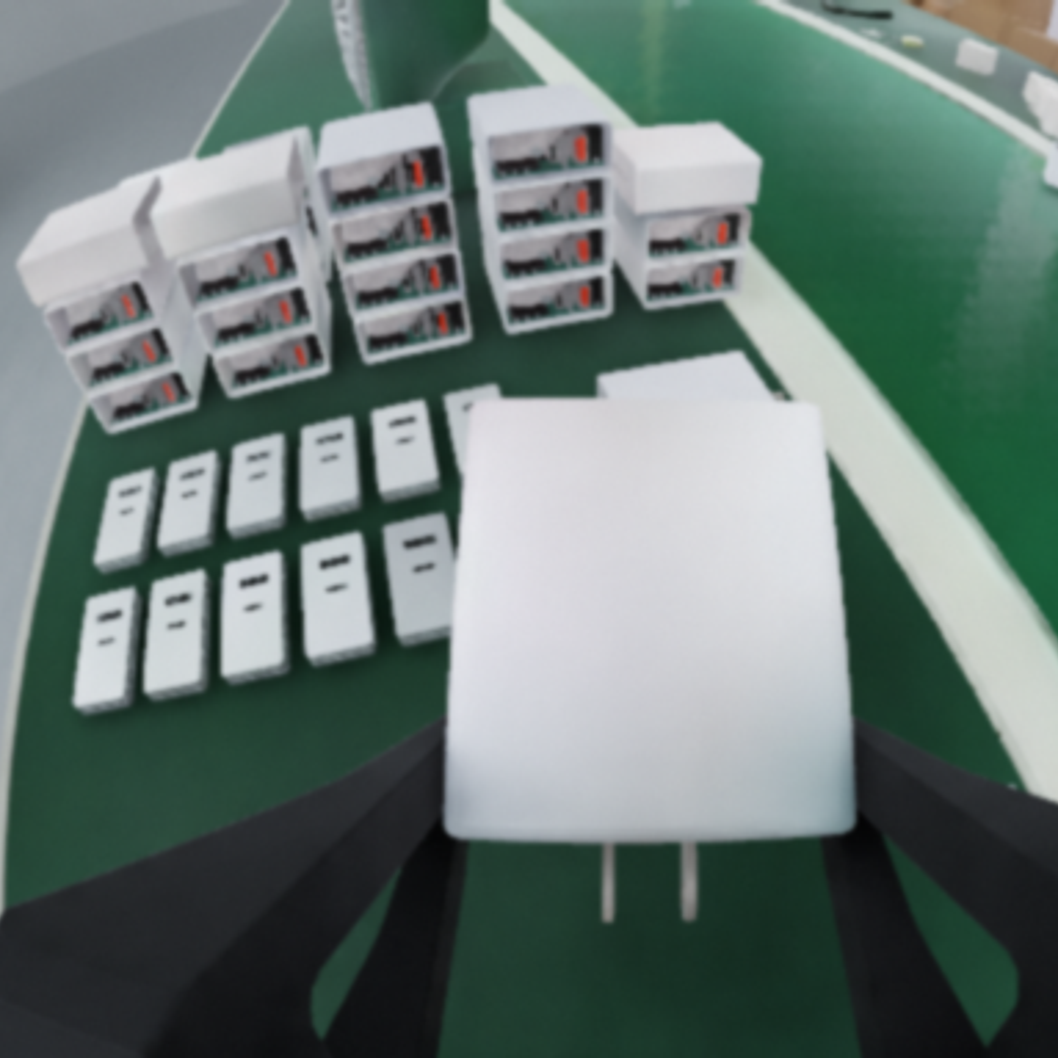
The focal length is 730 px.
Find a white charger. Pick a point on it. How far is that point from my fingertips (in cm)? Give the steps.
Where the fingertips would meet: pixel (645, 749), depth ≈ 10.8 cm
White charger: pixel (587, 664), depth ≈ 9.2 cm
Forward = object depth - fingertip depth = 9.2 - 10.8 = -1.6 cm
Right of the fingertips ≈ -0.8 cm
Down from the fingertips ≈ -1.6 cm
Straight-line distance = √(forward² + right² + down²) = √((-1.6)² + (-0.8)² + (-1.6)²) = 2.4 cm
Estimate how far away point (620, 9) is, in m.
0.877
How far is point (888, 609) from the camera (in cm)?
24.6
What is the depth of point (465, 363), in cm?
33.0
